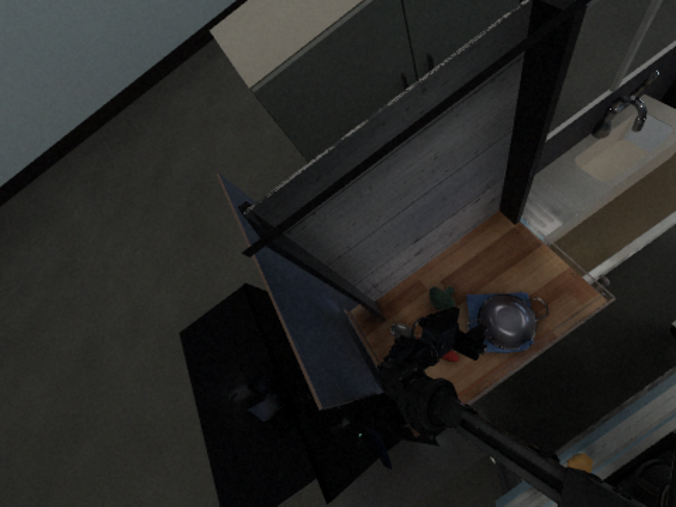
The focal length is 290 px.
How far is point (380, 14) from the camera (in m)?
0.74
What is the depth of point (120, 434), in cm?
131.3
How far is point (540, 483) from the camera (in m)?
0.20
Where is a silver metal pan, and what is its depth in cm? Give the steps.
Location: (493, 313)
Endpoints: (494, 345), (518, 297)
Apparent size = sqrt((518 - 494)^2 + (345 - 297)^2) = 54 px
True size: about 9.3 cm
Distance = focal length * true size / apparent size = 290 * 9.3 / 54 = 49.9 cm
